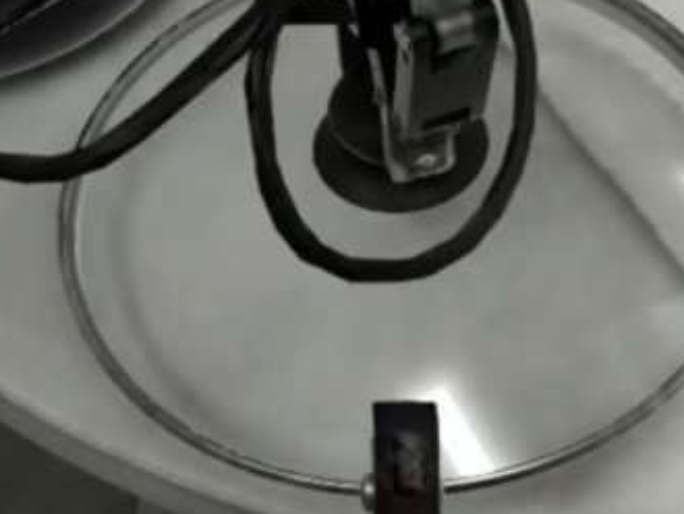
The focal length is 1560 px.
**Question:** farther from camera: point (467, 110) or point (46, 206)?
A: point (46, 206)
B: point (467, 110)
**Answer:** A

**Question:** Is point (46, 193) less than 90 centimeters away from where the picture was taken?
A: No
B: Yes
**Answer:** B

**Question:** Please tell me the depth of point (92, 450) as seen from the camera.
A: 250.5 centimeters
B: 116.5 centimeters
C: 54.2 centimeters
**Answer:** C

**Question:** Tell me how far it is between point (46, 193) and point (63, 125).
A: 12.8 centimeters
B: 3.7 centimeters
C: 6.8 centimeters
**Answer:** B

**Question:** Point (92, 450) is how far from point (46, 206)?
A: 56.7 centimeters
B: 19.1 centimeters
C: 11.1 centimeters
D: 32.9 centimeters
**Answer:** C

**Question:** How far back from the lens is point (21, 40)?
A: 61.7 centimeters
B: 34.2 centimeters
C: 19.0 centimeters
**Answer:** A

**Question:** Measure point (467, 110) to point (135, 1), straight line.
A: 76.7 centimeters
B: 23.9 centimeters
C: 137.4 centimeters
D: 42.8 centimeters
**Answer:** B

